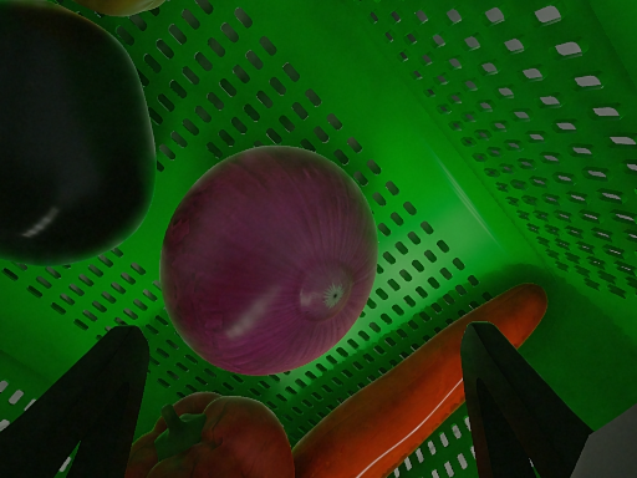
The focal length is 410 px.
Query: my fingertips and pixel (x=509, y=245), less than 200 mm apart? Reply YES or NO.
Result: YES.
Query: Compute the distance along the gripper's forward axis from the finger tips to the purple onion. I need it in millimeters.
Result: 9 mm.
Query: Left of the end effector or right of it, where's pixel (x=153, y=279)?
Result: Left.
Query: Does the extended centerline of the gripper come within 38 mm of pixel (x=30, y=247)? Reply YES or NO.
Result: NO.
Query: Pixel (x=30, y=247) — depth, in millimeters?
Result: 107 mm.
